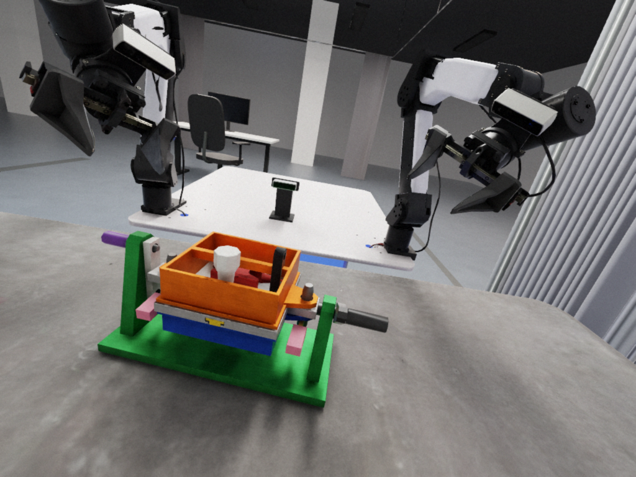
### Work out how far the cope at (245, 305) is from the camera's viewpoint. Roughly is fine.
The camera sees the cope at (245, 305) at a depth of 26 centimeters.

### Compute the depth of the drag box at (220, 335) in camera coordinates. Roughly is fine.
From the lens, the drag box at (220, 335) is about 28 centimeters away.

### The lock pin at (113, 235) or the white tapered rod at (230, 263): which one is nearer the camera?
Between the lock pin at (113, 235) and the white tapered rod at (230, 263), the lens is nearest to the white tapered rod.

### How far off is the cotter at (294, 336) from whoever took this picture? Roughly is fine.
The camera's distance to the cotter at (294, 336) comes out to 28 centimeters.

